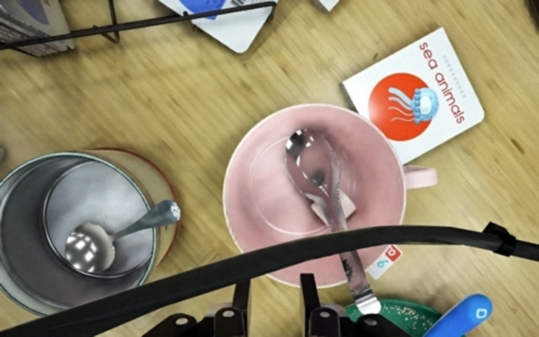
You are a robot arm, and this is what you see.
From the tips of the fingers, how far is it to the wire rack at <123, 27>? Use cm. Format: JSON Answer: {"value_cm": 21}
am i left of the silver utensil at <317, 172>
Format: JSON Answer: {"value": true}
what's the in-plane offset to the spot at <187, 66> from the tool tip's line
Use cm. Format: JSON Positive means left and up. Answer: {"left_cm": 7, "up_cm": 13}
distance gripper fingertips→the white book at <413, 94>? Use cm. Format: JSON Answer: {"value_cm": 22}
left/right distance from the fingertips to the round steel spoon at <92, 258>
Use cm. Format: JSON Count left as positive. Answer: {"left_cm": 15}
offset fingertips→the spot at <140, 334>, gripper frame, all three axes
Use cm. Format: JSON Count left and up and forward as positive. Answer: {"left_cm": 12, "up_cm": -11, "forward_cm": 12}
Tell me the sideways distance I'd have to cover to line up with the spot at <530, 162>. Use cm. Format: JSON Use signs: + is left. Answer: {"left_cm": -24}
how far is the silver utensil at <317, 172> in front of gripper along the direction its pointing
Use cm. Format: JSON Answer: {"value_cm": 13}
